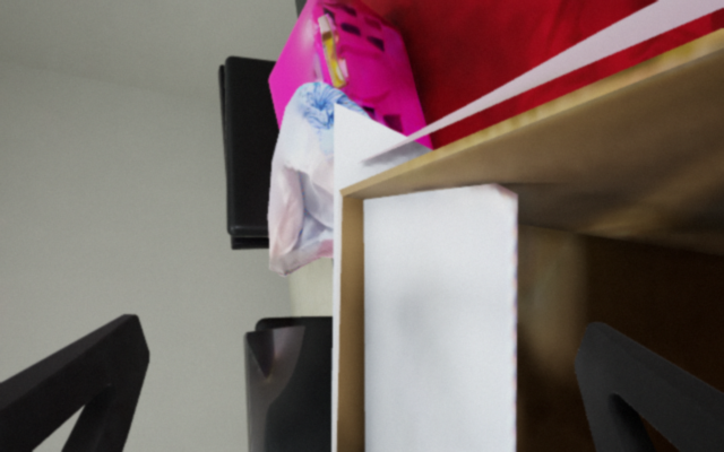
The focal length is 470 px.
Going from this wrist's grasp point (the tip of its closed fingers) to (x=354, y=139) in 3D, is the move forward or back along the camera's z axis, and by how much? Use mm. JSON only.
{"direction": "forward", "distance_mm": 47}

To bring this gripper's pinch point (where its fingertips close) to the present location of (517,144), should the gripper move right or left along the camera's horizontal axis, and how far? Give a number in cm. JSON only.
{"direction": "right", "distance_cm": 3.0}

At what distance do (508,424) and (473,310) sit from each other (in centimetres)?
2.8

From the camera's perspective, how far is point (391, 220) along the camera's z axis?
14.3cm

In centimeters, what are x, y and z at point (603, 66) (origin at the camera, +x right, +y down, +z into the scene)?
(17.4, -11.5, 34.1)

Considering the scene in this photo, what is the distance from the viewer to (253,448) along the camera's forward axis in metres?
0.642

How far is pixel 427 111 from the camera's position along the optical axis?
1.765ft

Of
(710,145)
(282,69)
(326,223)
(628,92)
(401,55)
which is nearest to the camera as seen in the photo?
(628,92)

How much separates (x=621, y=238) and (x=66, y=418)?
211 millimetres

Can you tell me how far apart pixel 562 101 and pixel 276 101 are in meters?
0.574

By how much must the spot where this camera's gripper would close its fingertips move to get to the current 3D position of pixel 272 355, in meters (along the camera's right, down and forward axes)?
(-0.134, 0.166, 0.593)

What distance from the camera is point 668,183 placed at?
0.383ft

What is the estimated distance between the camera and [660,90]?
0.068m

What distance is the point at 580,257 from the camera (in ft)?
0.649

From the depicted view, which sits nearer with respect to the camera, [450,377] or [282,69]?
[450,377]

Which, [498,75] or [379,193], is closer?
[379,193]

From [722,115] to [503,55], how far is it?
390mm

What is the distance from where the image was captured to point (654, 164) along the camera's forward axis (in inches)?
4.02

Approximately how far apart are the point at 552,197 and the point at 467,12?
412 mm

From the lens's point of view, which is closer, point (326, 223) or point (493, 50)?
point (326, 223)

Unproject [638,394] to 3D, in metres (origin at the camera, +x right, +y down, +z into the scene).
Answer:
(0.050, 0.031, 0.086)

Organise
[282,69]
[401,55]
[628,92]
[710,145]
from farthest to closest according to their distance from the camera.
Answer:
[282,69], [401,55], [710,145], [628,92]

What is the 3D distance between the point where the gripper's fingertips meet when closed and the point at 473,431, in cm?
4.0

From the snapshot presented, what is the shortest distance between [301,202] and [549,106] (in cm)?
35.6

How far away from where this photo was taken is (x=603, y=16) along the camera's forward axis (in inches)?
13.57

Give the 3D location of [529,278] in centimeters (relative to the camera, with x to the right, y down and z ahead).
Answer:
(6.5, 2.0, 18.2)

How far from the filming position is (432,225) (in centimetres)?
13.4
